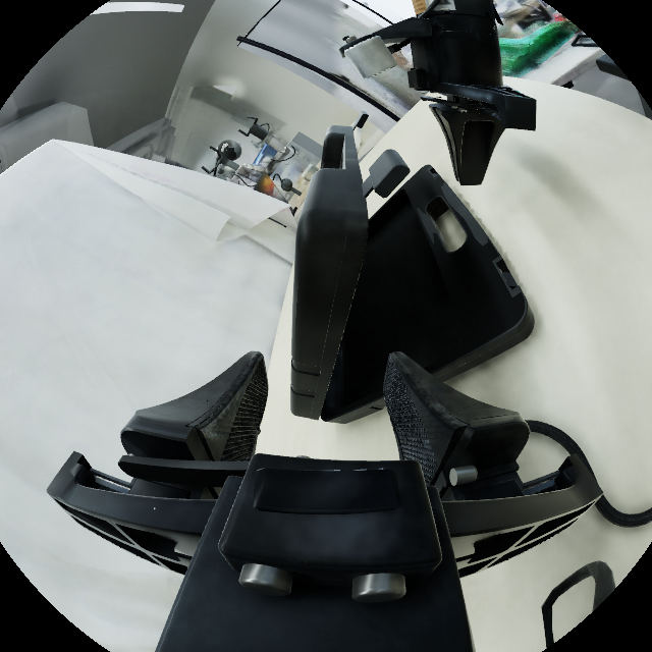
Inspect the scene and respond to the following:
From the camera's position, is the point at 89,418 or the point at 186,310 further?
the point at 186,310

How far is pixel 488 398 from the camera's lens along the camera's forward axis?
154 mm

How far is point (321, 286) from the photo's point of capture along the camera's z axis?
0.119 meters

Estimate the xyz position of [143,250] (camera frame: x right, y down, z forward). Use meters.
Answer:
(-0.417, -0.173, 0.500)

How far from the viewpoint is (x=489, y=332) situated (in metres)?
0.145

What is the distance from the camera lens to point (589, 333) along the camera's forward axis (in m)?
0.106

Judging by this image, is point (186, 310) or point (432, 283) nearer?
point (432, 283)

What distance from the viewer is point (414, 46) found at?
111mm

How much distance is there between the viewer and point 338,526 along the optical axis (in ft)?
0.074

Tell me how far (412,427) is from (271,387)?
0.445 meters

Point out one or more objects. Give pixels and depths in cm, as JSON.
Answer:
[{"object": "black case", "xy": [340, 299], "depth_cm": 12.3}]

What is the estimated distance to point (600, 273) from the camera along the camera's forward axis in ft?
0.346

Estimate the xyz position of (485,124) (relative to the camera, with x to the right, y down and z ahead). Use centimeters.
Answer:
(12.2, -15.4, 14.0)

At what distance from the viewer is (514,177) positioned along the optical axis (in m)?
0.191

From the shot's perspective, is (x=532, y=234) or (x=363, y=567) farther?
(x=532, y=234)

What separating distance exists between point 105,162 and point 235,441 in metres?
0.873

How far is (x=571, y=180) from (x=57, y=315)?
74.4 cm

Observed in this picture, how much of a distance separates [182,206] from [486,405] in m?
0.733
